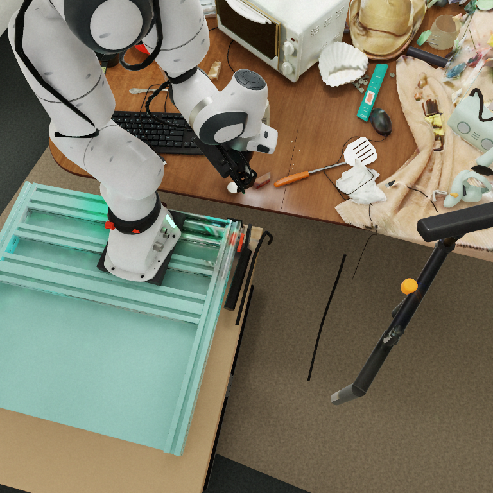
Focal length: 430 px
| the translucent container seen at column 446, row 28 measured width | 0.3 ft. |
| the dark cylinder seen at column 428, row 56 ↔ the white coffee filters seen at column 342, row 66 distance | 0.9 ft. |
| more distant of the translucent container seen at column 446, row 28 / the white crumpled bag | The translucent container. |
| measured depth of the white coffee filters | 4.6 ft. |
